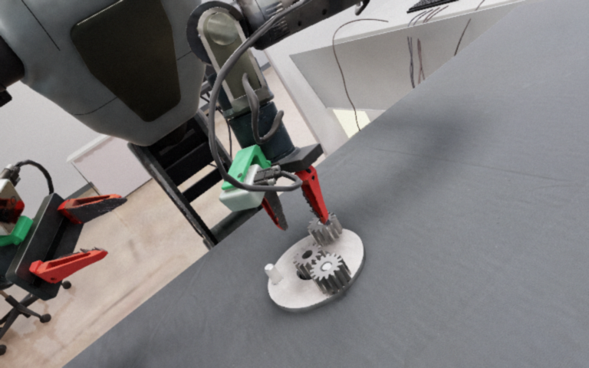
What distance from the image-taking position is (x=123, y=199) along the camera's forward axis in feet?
1.447

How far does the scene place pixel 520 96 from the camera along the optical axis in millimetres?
624

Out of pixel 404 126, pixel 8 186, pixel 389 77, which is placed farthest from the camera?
pixel 389 77

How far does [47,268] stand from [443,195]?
0.456 metres

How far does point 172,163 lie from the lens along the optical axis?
37.82 inches

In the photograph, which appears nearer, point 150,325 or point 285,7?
point 285,7

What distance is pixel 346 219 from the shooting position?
58.5cm

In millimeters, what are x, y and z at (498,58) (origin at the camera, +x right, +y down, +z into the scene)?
(390, -240, 774)

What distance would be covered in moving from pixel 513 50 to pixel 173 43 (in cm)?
63.4

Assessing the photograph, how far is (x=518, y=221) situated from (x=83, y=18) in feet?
2.063

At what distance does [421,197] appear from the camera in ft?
1.773

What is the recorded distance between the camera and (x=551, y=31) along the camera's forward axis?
0.753m

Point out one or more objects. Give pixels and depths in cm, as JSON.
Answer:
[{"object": "gear", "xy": [332, 282], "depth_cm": 45.3}]

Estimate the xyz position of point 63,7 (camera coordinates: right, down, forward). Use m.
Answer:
(-0.321, -0.246, 0.561)

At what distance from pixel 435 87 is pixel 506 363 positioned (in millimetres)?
605

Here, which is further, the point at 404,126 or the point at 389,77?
the point at 389,77

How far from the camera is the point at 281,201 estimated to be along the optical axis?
0.735 metres

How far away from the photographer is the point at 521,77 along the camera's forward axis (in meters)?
0.671
